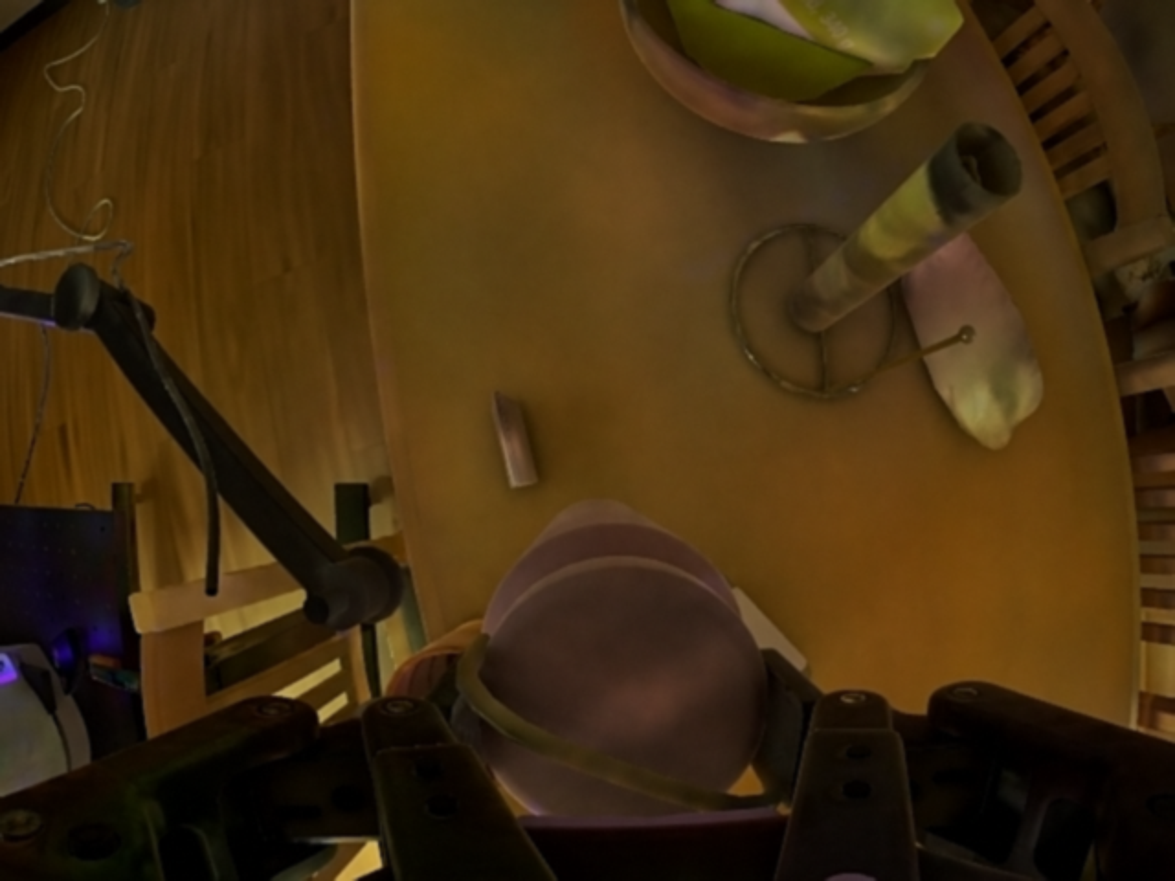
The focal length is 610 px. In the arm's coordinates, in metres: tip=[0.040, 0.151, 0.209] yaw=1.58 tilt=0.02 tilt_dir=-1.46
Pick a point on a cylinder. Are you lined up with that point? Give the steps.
Cylinder: at (950, 184)
Spot straight below the gripper: (606, 561)
Gap right in the picture ≈ 0.163 m
Gap up in the picture ≈ 0.184 m
Picture right, in the arm's axes = (cos(yaw), sin(yaw)) = (cos(1.58), sin(1.58)) = (-0.009, 1.000)
Picture up, in the arm's axes = (-sin(yaw), cos(yaw)) = (-1.000, -0.009)
Move = gap right × picture right + gap up × picture up = 0.163 × (-0.009, 1.000) + 0.184 × (-1.000, -0.009) = (-0.185, 0.161) m
New position = tip + move = (0.040, 0.151) + (-0.185, 0.161) = (-0.145, 0.312) m
Length of the move = √((-0.185)² + 0.161²) = 0.245 m
Lined up (within 0.02 m)? 0.245 ≥ 0.02, so no
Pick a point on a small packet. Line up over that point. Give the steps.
Small packet: at (518, 465)
Spot straight below the gripper: (606, 561)
Gap right in the picture ≈ -0.061 m
Gap up in the picture ≈ 0.060 m
Picture right, in the arm's axes = (cos(yaw), sin(yaw)) = (cos(1.58), sin(1.58)) = (-0.009, 1.000)
Picture up, in the arm's axes = (-sin(yaw), cos(yaw)) = (-1.000, -0.009)
Move = gap right × picture right + gap up × picture up = -0.061 × (-0.009, 1.000) + 0.060 × (-1.000, -0.009) = (-0.059, -0.062) m
New position = tip + move = (0.040, 0.151) + (-0.059, -0.062) = (-0.019, 0.089) m
Length of the move = √((-0.059)² + (-0.062)²) = 0.086 m
Lined up already (within 0.02 m)? 0.086 ≥ 0.02, so no
